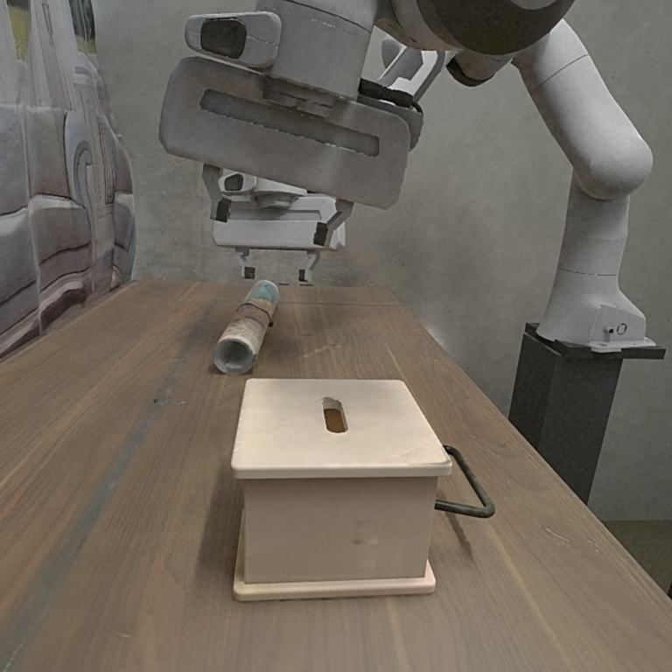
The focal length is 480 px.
### Tell me the distance from the camera to the rolled map at [263, 294]. Roughly is fine.
41 in

### Would the spot at [500, 445] be farther from the viewpoint than the light wooden box at [292, 537]? Answer yes or no.
Yes

### Let me know the depth of the spot at [573, 197]. Roughly is fine.
38 in

### Camera distance of the spot at [416, 94]? Roughly is fine.
27 in

